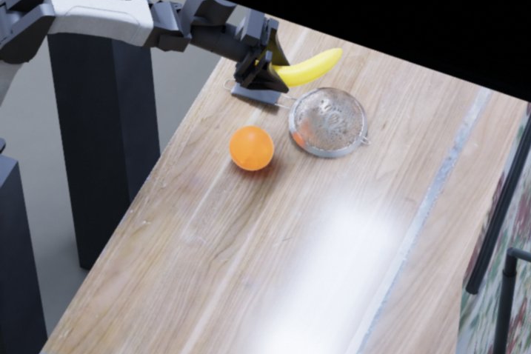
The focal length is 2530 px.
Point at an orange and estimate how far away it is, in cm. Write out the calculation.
Pixel: (246, 153)
Opposite edges: (229, 148), (273, 148)
Size in pixels = 273 - 229 = 44 px
Physical size ≈ 7.8 cm
Distance from the camera = focal length * physical size / size in pixels = 2530 * 7.8 / 44 = 448.5 cm
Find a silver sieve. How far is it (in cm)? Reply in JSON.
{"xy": [264, 96], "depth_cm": 449.8}
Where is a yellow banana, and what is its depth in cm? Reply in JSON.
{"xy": [309, 68], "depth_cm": 434.0}
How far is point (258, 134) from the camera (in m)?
4.379
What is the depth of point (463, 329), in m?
3.335
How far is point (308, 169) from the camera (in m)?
4.427
